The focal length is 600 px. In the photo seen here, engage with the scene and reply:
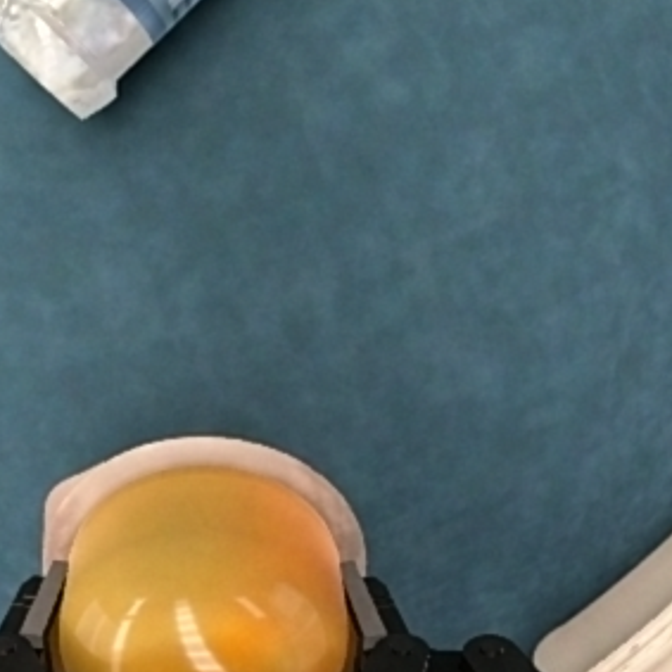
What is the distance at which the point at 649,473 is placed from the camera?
0.867ft

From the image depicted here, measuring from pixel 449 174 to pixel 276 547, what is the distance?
14.8 centimetres

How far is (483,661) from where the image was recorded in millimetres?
116

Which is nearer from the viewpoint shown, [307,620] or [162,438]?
[307,620]

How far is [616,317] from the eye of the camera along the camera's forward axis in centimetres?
24.5

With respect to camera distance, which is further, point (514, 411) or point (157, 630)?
point (514, 411)

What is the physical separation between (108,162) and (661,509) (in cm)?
29.7

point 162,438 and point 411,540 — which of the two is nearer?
point 162,438

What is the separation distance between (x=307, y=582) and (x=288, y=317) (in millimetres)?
109

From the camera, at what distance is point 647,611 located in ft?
0.776

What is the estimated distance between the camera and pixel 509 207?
22.6cm

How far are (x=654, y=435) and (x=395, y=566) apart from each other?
0.130 meters

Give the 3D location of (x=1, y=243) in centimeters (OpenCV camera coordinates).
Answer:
(-12.0, -2.9, 19.3)

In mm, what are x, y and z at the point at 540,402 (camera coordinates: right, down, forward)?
(84, 31, 244)

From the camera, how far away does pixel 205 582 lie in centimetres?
11.7

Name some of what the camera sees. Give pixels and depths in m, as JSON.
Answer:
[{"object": "jelly cup", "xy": [155, 559], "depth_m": 0.120}, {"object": "cream plastic tray", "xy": [666, 630], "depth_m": 0.214}]

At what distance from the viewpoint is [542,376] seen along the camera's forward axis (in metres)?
0.242

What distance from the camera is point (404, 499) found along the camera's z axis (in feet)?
0.785
